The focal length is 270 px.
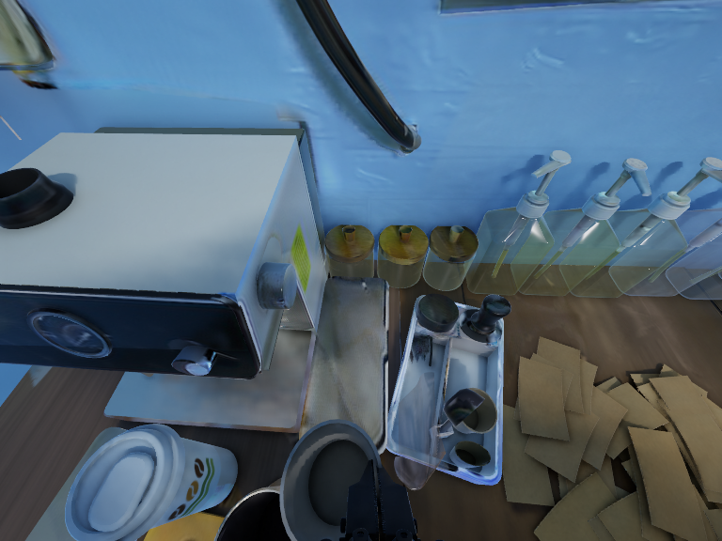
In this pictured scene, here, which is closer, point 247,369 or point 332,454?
point 332,454

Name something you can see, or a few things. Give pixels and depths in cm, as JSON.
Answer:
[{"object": "white paper cup", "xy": [128, 495], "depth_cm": 23.1}, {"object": "pump bottle", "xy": [503, 246], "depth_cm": 43.6}, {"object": "card sleeve", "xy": [557, 350], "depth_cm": 47.5}]

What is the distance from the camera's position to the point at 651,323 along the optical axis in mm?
508

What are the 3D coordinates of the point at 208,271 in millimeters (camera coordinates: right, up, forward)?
(-113, -1, 203)

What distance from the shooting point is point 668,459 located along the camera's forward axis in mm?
368

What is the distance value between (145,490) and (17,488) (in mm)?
347

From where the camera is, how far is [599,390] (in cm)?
43.3

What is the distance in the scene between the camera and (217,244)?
219 mm

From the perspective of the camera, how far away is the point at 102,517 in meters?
0.222

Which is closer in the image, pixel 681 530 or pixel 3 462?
pixel 681 530

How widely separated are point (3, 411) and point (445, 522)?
27.57 inches

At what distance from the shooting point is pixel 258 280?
223 mm

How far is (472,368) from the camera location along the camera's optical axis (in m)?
0.461

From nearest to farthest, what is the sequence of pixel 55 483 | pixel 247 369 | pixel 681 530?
pixel 247 369, pixel 681 530, pixel 55 483

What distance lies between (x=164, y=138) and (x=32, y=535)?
1.561 feet

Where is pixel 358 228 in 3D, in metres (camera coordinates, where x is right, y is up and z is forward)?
(-0.004, 0.080, 0.526)

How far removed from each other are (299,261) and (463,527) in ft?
1.308

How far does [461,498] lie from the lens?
36.7cm
